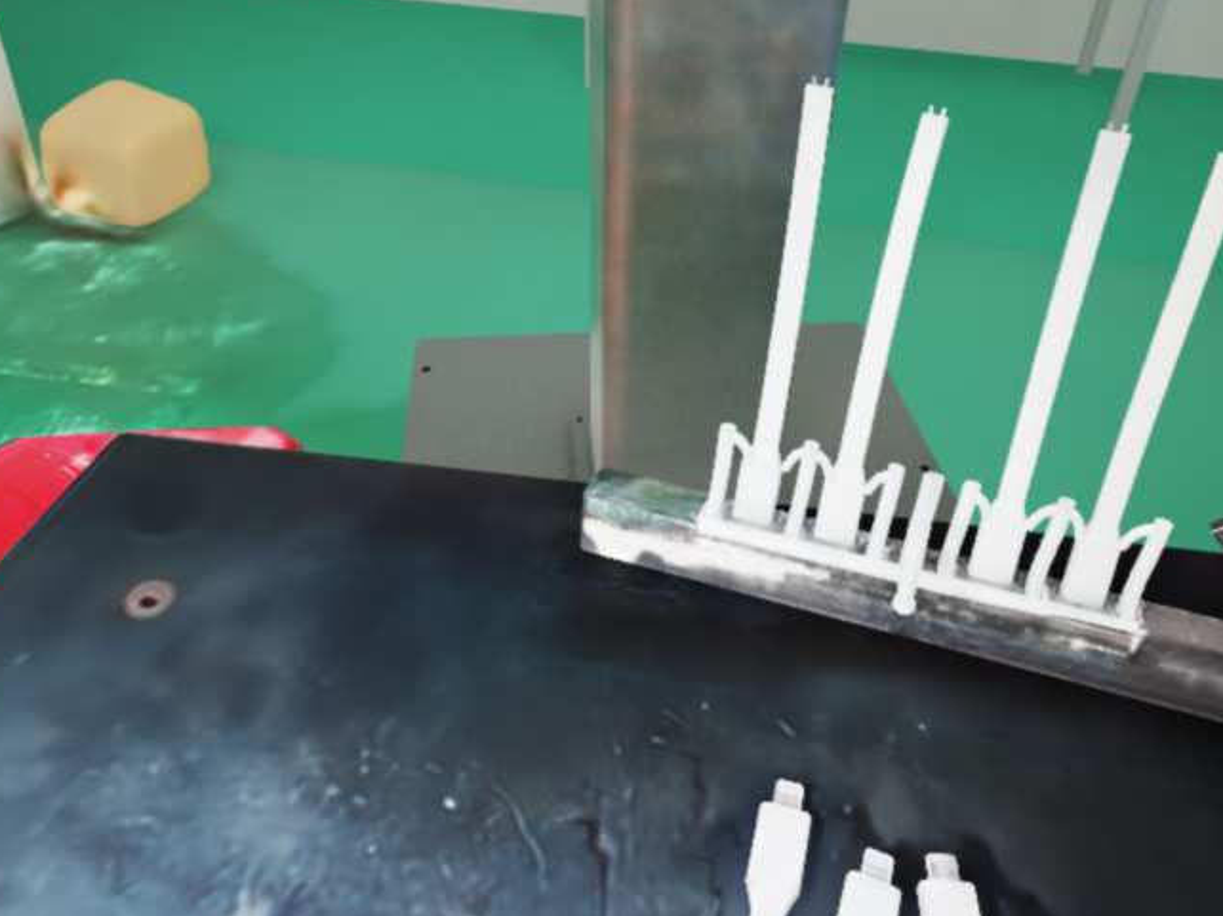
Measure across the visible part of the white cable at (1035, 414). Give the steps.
Physical size: about 11.2 cm
Endpoints: (988, 580), (1116, 131)
Size in the image = sqrt((1116 - 988)^2 + (580 - 131)^2) = 467 px
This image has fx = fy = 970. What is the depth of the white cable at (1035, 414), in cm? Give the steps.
Depth = focal length * physical size / size in the image = 970 * 11.2 / 467 = 23.3 cm
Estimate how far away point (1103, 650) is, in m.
0.240
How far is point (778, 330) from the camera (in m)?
0.251
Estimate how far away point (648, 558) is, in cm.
27.2
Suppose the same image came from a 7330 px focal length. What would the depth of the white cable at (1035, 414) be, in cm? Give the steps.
Depth = focal length * physical size / size in the image = 7330 * 11.2 / 467 = 175.8 cm
